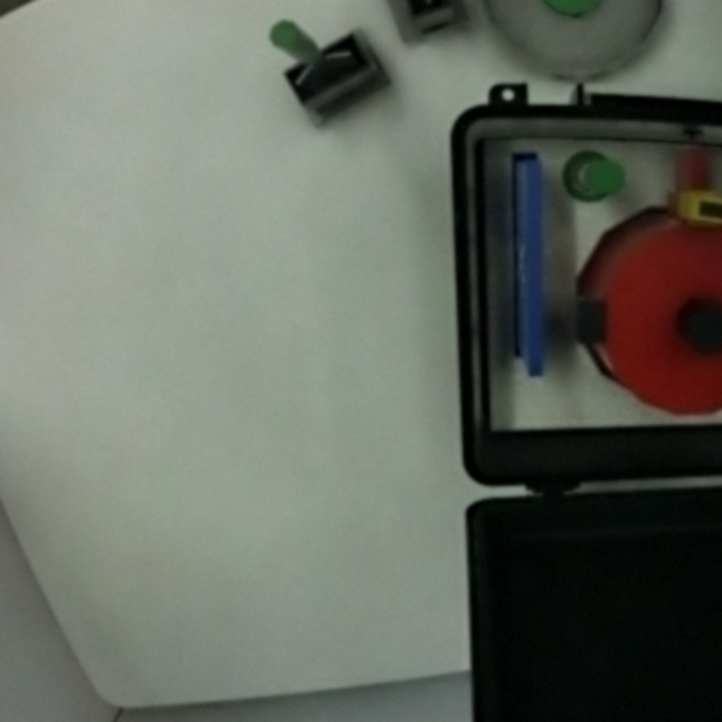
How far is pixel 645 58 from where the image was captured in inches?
16.54

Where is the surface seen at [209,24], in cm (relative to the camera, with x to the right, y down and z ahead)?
(-11.3, -23.4, 45.2)

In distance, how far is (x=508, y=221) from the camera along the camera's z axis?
420 millimetres

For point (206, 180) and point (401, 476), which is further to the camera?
point (401, 476)

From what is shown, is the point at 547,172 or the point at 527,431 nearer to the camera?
the point at 547,172

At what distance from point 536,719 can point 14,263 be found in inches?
19.21

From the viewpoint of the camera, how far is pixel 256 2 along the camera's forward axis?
445 mm

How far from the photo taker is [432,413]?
1.654 feet

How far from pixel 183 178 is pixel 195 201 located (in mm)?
19

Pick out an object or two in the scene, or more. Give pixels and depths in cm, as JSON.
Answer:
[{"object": "holder", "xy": [337, 95], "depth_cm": 44.6}, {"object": "red pot lid", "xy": [698, 342], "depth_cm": 34.7}, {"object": "blue panel", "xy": [532, 182], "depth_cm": 35.8}, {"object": "black box", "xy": [597, 629], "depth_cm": 31.3}]

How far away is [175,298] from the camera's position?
506 millimetres

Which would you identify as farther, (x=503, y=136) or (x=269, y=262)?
(x=269, y=262)

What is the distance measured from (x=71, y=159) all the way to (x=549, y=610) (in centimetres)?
44.7

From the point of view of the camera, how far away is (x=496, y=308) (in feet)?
1.427

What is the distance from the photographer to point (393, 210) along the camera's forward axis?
471 mm

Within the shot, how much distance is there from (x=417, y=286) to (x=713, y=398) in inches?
8.24

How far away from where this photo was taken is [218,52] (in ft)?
1.499

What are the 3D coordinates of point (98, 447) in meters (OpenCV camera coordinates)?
(-0.214, 0.063, 0.546)
